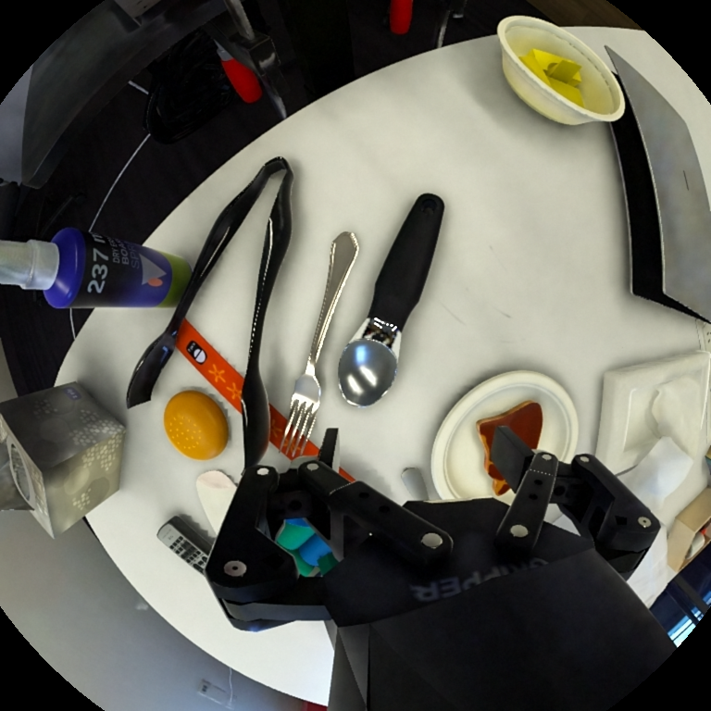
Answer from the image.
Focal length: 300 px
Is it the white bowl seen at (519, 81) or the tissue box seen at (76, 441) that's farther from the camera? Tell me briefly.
The tissue box, I'd say.
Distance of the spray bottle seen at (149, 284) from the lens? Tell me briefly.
I'd say 0.184 m.
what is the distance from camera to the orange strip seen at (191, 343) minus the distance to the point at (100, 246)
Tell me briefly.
It's 0.119 m deeper.
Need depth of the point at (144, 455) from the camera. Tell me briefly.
Depth: 0.274 m.
